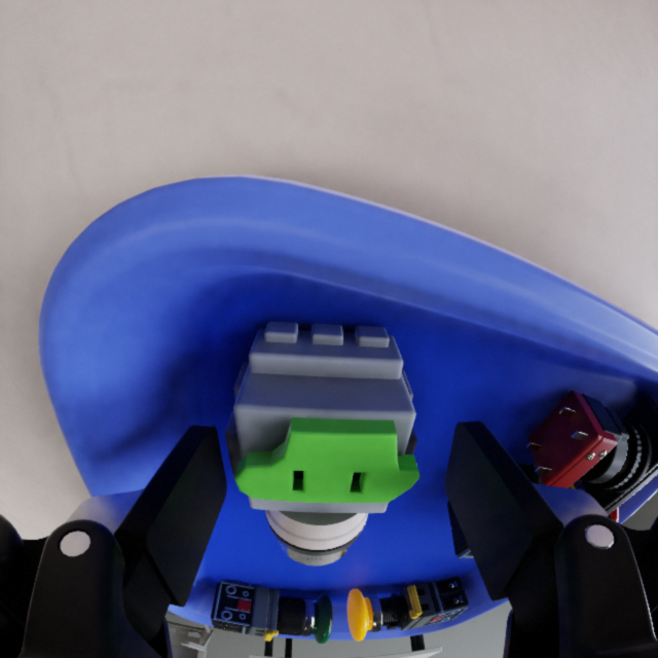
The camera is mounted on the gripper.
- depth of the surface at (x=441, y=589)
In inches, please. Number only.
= 6.4
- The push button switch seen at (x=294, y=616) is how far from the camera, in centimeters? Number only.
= 15.3
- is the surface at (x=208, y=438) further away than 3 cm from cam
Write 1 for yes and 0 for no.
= 1
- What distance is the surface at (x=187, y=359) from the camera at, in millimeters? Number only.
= 79
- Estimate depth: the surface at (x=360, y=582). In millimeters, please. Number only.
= 166
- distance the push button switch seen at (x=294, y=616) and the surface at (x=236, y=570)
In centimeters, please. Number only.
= 5.1
